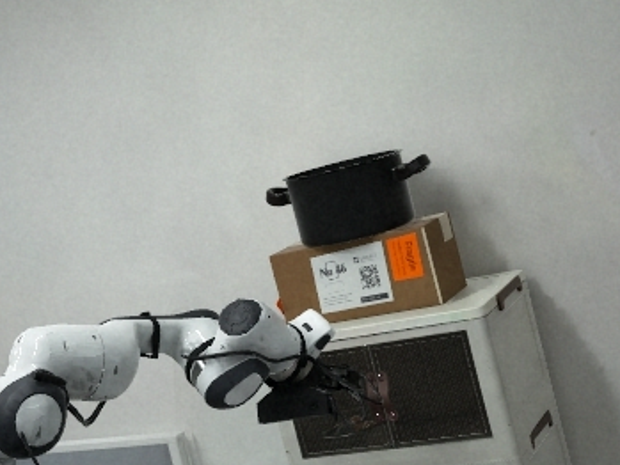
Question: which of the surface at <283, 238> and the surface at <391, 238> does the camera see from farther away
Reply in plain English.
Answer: Farther: the surface at <283, 238>

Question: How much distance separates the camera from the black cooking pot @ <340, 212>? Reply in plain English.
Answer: Approximately 2.33 metres.

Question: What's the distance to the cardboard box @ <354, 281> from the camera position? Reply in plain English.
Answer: Maybe 2.38 metres.

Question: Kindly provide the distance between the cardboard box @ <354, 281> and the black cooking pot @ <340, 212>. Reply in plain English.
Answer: Around 0.14 metres.

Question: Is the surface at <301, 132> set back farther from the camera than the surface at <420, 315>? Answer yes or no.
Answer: Yes

